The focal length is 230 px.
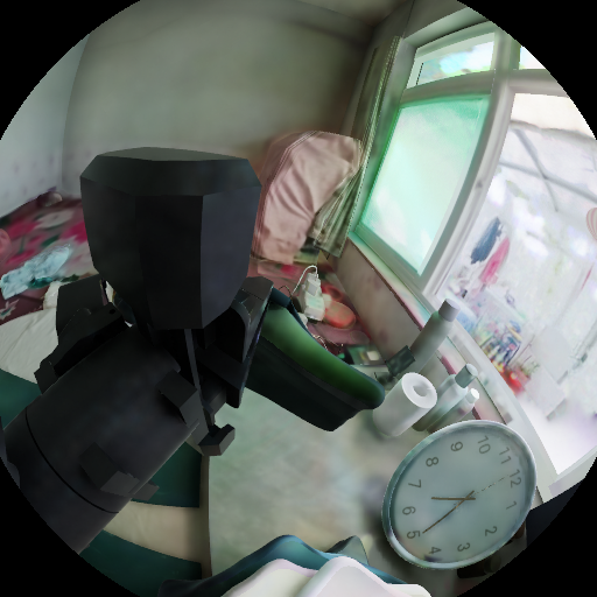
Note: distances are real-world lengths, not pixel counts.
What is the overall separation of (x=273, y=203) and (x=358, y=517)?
1.335m

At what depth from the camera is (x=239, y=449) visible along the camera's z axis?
35.9 centimetres

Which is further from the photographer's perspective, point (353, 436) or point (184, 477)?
point (353, 436)

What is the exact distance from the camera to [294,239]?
1.297 m

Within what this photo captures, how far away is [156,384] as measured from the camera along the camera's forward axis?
0.222 ft

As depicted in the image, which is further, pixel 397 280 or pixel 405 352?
pixel 397 280

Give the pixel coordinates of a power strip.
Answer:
(308, 301)

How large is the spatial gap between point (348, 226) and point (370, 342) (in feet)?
2.259

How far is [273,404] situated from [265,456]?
0.124m

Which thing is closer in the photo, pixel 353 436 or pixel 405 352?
pixel 353 436

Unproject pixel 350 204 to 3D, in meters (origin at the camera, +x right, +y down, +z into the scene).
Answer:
(0.293, -0.529, 1.219)

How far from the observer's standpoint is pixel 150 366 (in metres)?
0.069

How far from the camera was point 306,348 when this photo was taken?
0.486 ft

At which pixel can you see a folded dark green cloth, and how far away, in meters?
(301, 376), 0.191 meters

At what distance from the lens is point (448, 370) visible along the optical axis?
536mm

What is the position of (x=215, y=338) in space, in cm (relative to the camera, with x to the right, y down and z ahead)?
(-3.7, 1.8, 9.7)

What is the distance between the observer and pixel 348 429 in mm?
453

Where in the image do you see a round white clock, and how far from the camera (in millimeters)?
(428,505), 250 millimeters

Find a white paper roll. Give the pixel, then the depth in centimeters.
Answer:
[398, 414], 42.1 centimeters

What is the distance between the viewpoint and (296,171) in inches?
44.36

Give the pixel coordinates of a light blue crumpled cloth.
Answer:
(57,253)

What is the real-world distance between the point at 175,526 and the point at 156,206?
48.9cm
